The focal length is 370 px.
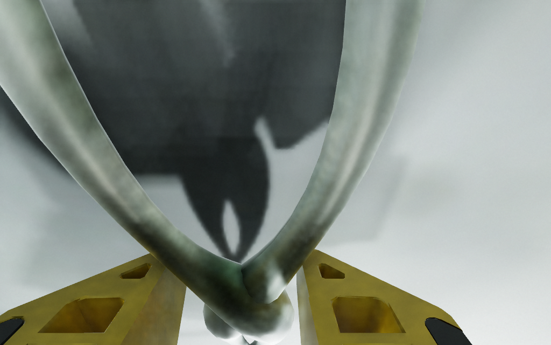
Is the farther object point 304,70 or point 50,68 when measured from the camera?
point 304,70

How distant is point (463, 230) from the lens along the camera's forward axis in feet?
0.427

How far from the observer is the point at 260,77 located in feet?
0.276

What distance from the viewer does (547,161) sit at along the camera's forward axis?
0.105 meters

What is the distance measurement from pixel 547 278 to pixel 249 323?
13.8 cm

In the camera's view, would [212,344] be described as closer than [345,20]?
No

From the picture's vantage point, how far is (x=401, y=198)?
0.116 metres

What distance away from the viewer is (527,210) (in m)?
0.122

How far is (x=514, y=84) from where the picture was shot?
0.086 m

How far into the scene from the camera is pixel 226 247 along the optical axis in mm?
137

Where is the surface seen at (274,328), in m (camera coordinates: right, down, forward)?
(0.000, 0.040, 0.096)

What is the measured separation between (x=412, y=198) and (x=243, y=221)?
0.055 metres

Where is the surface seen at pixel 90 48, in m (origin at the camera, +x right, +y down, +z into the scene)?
(-0.039, -0.026, 0.078)

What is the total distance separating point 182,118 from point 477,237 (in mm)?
110

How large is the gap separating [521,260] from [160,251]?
0.140 m

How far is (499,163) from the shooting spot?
0.346 ft

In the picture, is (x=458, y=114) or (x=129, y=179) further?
(x=458, y=114)
